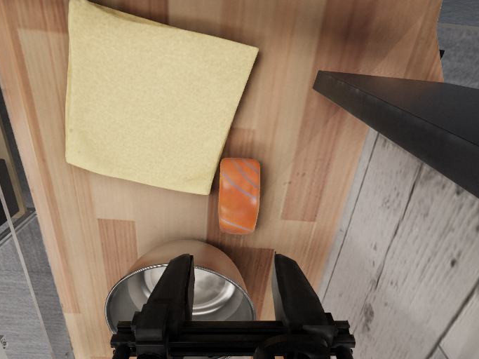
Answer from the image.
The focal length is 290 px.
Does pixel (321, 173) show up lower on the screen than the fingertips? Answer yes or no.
no

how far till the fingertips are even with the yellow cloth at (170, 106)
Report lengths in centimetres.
approx. 7 centimetres

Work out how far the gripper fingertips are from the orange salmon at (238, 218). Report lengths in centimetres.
approx. 5 centimetres

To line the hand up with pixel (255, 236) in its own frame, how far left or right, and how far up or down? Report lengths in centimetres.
2 centimetres to the right / 3 centimetres down

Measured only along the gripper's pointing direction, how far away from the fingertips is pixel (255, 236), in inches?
approx. 3 inches

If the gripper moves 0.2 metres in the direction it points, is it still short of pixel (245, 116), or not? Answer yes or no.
no

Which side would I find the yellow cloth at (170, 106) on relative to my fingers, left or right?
left

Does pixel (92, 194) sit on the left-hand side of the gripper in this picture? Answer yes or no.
yes

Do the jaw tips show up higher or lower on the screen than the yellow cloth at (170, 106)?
lower

